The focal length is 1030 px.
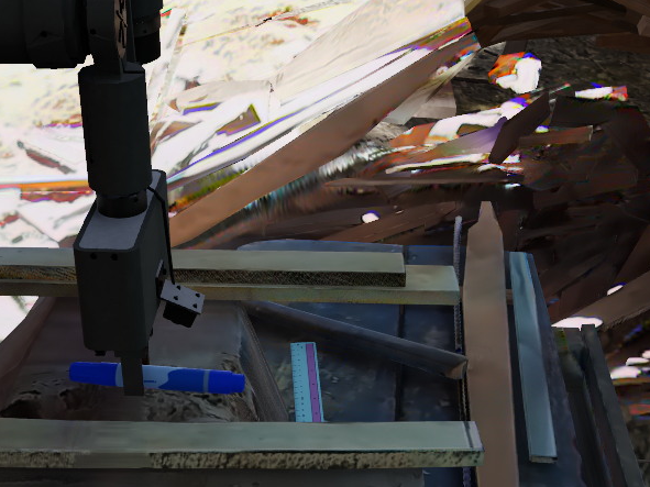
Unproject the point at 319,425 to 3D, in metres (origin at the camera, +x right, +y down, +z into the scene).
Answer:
(-0.004, 0.140, 0.792)

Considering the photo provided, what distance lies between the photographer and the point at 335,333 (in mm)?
1171

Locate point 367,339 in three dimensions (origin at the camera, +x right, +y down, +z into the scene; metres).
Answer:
(0.048, 0.107, 1.154)

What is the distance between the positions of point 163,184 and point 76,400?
203mm

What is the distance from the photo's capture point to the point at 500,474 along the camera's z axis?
99.1 centimetres

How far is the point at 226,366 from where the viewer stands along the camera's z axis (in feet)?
2.923

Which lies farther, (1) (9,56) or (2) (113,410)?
(2) (113,410)

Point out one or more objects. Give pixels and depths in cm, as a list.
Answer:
- blue marker (165, 373): 82.3 cm
- long brown plank (484, 365): 113.8 cm
- pale wooden slat (388, 267): 97.4 cm

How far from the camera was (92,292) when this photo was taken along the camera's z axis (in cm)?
71.4

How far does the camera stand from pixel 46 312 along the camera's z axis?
3.159 ft

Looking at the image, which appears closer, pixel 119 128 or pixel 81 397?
pixel 119 128

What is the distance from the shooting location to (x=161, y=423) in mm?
789

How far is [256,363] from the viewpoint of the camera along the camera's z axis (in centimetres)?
97.0

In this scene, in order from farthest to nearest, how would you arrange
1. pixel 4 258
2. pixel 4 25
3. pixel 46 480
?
pixel 4 258 → pixel 46 480 → pixel 4 25

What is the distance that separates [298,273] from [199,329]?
0.107 metres

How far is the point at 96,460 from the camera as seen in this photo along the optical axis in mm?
762

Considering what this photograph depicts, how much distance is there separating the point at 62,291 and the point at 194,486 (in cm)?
29.4

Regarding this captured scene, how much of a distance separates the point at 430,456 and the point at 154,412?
0.755ft
